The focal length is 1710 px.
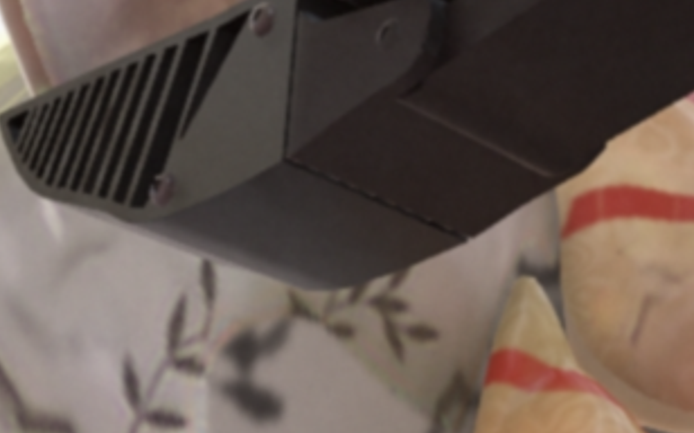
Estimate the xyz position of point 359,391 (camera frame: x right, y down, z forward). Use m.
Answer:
(0.003, 0.037, 0.363)

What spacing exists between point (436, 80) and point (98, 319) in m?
0.165

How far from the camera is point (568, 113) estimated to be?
170mm

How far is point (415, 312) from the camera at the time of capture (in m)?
0.378

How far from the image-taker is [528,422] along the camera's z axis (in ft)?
1.244

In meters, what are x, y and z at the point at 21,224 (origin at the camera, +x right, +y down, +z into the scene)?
(-0.058, 0.001, 0.307)

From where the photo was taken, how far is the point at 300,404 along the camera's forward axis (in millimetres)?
351

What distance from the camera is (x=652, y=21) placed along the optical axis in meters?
0.159

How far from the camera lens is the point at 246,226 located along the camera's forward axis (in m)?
0.188

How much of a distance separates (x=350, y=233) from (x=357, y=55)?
0.026 metres

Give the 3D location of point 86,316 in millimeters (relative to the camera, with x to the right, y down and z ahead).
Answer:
(-48, 18, 315)

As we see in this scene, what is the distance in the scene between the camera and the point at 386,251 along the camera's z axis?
7.56 inches

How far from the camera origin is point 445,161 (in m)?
0.176

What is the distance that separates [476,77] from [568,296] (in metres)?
0.253

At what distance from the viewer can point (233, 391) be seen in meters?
0.339
